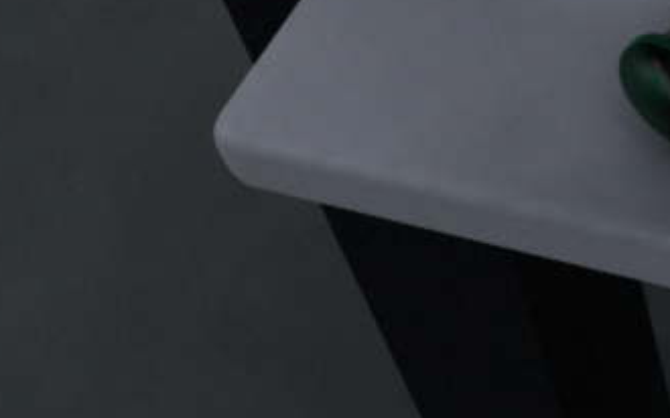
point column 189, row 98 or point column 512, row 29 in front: Point column 512, row 29.
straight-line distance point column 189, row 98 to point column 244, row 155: 1.278 m.
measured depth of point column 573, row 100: 0.440 m.
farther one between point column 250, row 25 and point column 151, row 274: Point column 151, row 274.
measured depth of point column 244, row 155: 0.476 m.
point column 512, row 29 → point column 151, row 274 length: 1.141 m.
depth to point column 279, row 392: 1.421 m.
